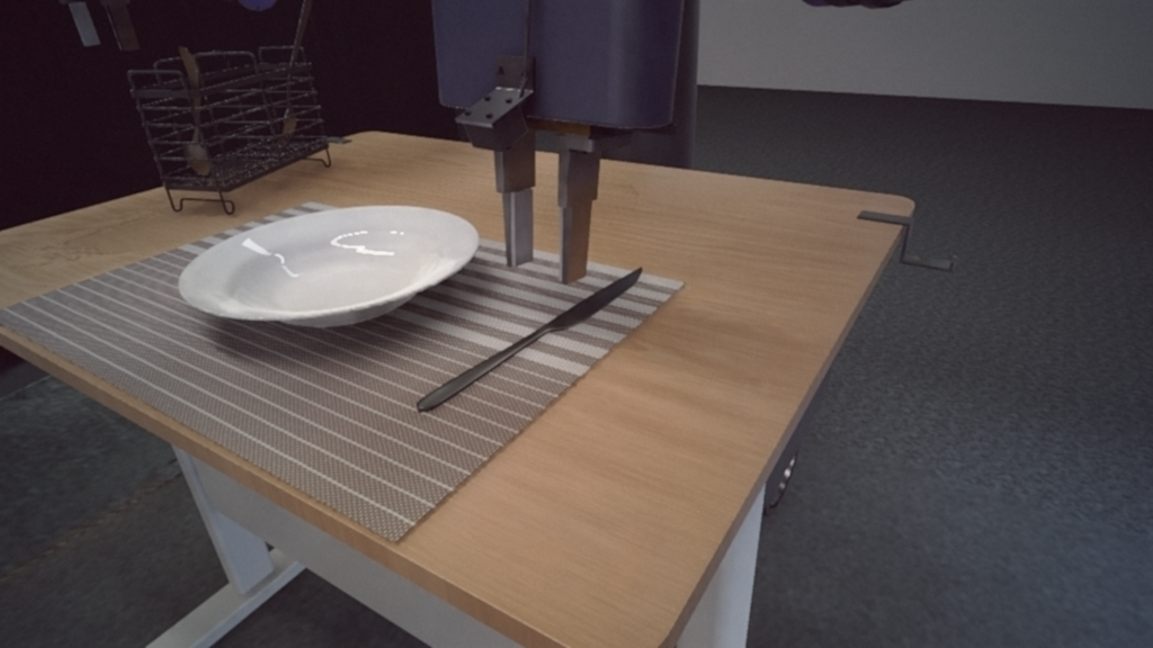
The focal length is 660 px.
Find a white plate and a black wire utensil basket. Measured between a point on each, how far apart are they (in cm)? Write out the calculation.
White plate: pixel (376, 246), depth: about 55.8 cm
Black wire utensil basket: pixel (244, 161), depth: about 77.1 cm
Gap across the image: about 25.1 cm
Depth gap = 77.1 - 55.8 = 21.3 cm
Distance = sqrt(gap across the image^2 + depth gap^2) = sqrt(25.1^2 + 21.3^2) = 32.9 cm
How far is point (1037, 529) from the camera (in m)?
1.078
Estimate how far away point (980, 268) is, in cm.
195.7
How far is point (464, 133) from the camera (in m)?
2.163
